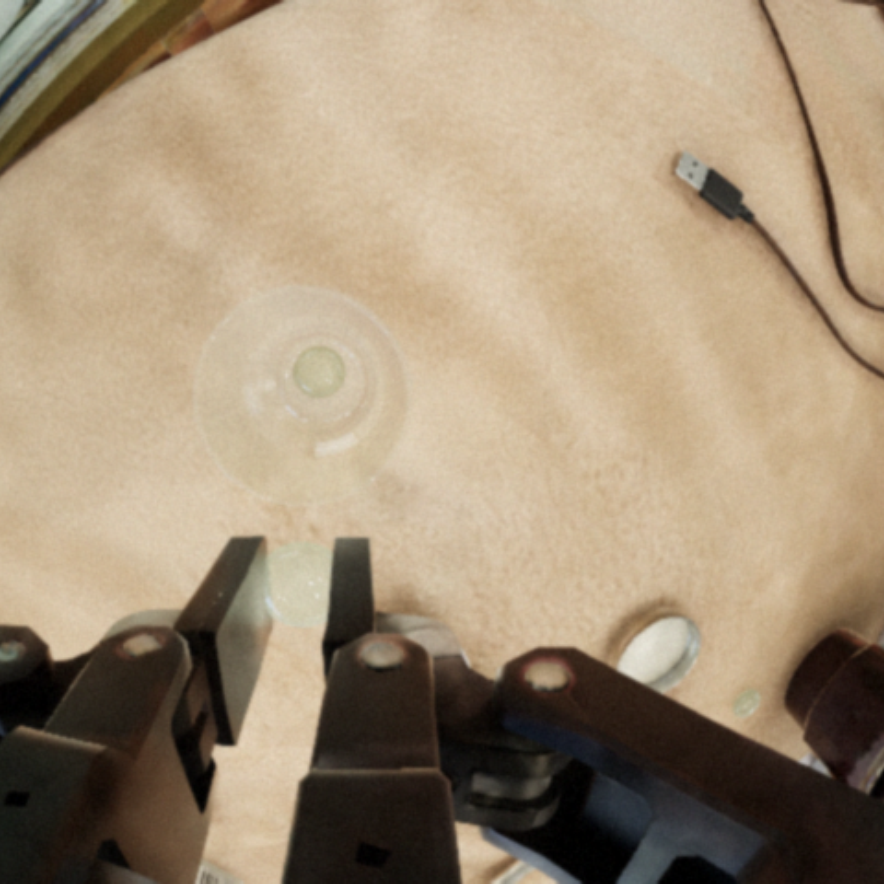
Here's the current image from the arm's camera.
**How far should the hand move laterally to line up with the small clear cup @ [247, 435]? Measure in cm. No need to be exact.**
For the small clear cup @ [247, 435]: 2 centimeters to the left.

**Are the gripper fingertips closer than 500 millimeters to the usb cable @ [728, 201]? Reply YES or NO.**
YES

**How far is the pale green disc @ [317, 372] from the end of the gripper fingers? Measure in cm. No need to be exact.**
I'd put it at 8 centimeters.

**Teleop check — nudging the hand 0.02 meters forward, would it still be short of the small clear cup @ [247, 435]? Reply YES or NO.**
YES

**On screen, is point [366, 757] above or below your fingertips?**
In the image, point [366, 757] is below the fingertips.

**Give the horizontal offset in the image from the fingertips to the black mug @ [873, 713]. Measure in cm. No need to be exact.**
Estimate: 25 centimeters to the right.

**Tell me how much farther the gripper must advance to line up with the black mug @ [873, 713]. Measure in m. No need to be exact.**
Still 0.01 meters.

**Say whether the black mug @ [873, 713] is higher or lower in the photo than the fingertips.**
The black mug @ [873, 713] is lower in the photo.

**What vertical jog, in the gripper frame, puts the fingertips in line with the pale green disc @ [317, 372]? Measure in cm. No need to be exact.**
The up/down move of the end effector in its own frame that lines it up with the pale green disc @ [317, 372] is 4 centimeters up.

